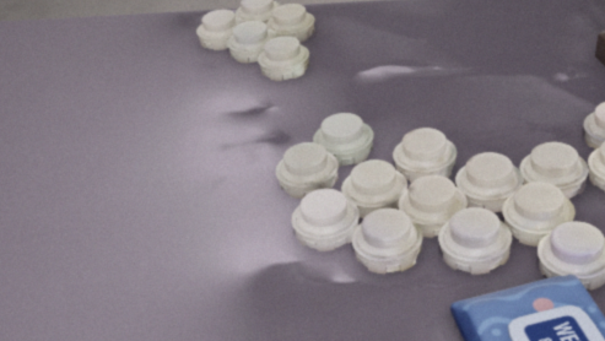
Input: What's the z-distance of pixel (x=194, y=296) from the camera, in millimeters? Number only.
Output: 825
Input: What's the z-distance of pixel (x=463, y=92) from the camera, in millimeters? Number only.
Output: 1043
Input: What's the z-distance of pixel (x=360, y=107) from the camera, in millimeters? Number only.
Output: 1045
